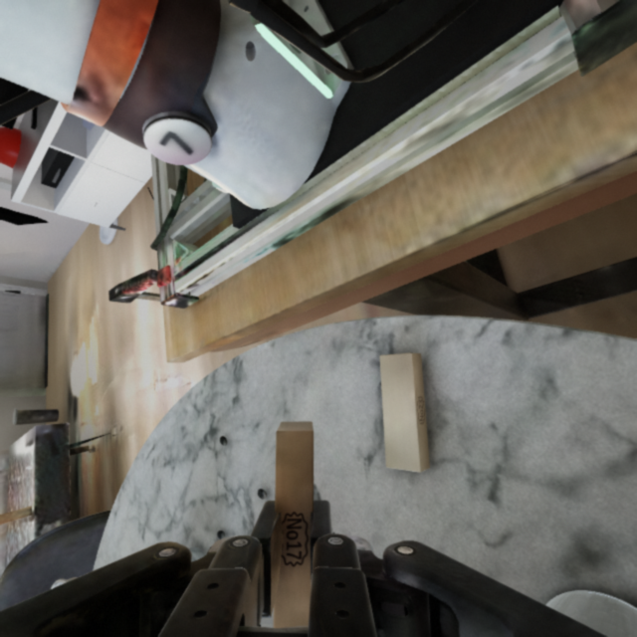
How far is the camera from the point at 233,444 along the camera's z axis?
378 millimetres

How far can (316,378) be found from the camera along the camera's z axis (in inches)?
12.47

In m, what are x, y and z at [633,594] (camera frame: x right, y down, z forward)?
(0.148, 0.130, 0.176)

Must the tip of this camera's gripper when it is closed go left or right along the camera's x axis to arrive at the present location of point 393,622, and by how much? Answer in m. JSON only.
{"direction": "right", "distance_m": 0.027}

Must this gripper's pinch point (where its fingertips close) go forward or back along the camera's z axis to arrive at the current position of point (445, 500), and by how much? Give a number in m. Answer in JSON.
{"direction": "forward", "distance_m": 0.089}

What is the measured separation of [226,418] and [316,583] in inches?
13.03

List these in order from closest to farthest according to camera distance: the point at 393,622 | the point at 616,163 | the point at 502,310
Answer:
1. the point at 393,622
2. the point at 616,163
3. the point at 502,310

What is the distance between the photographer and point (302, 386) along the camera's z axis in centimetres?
32.6

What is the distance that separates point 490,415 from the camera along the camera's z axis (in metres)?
0.225

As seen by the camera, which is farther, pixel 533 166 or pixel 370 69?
pixel 533 166

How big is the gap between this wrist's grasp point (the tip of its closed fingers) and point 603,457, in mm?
158

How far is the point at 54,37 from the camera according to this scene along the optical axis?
0.198 meters

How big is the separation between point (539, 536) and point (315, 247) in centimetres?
28.2

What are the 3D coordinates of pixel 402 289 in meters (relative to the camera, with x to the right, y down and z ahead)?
(0.095, -0.033, 0.423)

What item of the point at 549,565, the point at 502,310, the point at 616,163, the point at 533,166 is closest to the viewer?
the point at 549,565

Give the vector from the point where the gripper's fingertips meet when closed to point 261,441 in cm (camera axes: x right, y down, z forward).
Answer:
(-4.5, 3.4, 20.5)

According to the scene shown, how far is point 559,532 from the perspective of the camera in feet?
0.645

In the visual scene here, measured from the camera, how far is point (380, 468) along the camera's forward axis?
0.880 feet

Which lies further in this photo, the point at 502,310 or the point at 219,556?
the point at 502,310

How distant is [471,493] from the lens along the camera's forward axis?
0.227m

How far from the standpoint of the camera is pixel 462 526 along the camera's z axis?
228 millimetres

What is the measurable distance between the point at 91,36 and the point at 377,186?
0.704 ft

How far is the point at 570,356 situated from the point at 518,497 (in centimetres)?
8.4

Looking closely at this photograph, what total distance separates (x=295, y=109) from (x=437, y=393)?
0.777ft

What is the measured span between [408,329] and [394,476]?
10.2cm

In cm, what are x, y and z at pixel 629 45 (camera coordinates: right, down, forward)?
(18.3, -16.1, 22.0)

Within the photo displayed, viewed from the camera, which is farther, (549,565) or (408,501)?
(408,501)
